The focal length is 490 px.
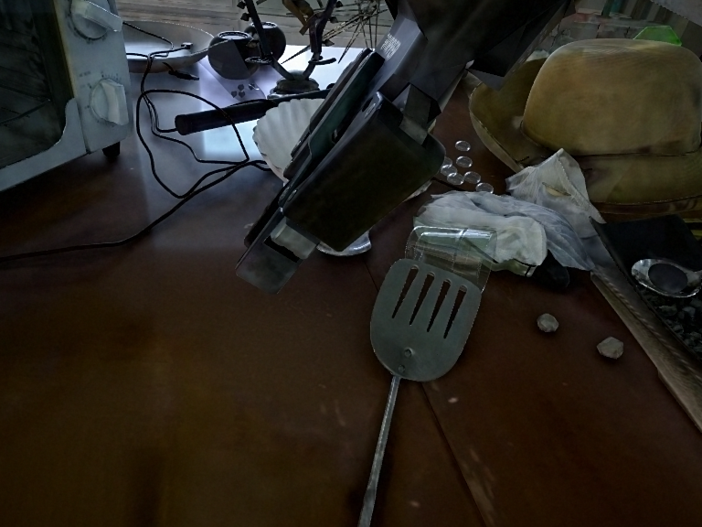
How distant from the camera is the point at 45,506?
0.760 feet

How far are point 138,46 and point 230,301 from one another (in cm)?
63.5

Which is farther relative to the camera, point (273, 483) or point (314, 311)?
point (314, 311)

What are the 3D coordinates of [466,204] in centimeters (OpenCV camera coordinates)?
(10.4, -5.3, 43.8)

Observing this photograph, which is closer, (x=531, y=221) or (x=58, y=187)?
(x=531, y=221)

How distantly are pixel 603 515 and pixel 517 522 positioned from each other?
0.160 ft

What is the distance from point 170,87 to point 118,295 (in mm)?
436

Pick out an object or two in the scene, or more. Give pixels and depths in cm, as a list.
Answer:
- slotted spatula [411, 351]: 32.1 cm
- dark metal ornament [291, 81]: 68.6 cm

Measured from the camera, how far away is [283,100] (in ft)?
1.82

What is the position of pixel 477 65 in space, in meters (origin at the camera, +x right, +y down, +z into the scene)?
(0.045, -0.070, 0.172)

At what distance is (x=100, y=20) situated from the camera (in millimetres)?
402

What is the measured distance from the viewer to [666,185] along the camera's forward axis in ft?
1.66

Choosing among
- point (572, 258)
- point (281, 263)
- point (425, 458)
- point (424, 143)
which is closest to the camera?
point (424, 143)

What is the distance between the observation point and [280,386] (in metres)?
0.30

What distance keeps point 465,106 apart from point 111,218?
544mm

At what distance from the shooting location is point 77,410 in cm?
27.3

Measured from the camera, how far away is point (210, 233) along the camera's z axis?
41.9cm

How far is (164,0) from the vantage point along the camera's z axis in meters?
1.72
